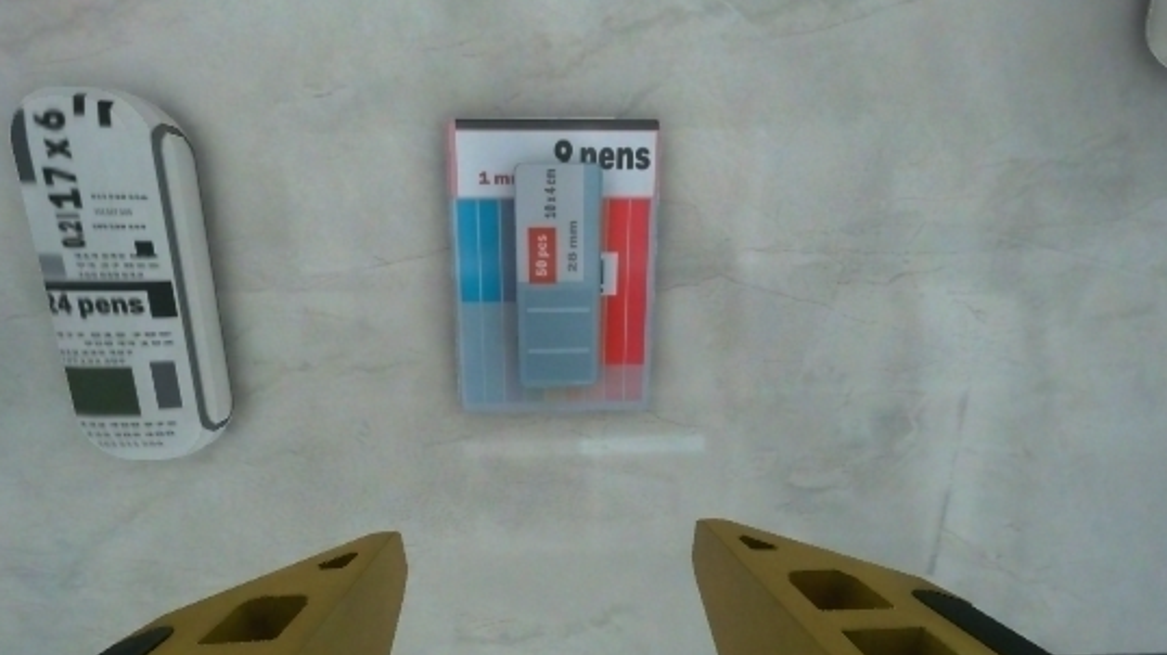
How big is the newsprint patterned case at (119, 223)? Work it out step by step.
Real size ≈ 15.9 cm
Edge pixels: (87, 87), (175, 457)
Size in pixels = sqrt((175 - 87)^2 + (457 - 87)^2) = 380 px
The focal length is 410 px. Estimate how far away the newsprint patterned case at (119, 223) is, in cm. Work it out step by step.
Distance = focal length * real size / size in pixels = 410 * 15.9 / 380 = 17.2 cm
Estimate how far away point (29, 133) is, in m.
0.16
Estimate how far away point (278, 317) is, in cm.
20.8
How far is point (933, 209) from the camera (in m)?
0.21
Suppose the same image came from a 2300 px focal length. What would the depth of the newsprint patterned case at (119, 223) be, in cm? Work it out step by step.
Distance = focal length * real size / size in pixels = 2300 * 15.9 / 380 = 96.2 cm
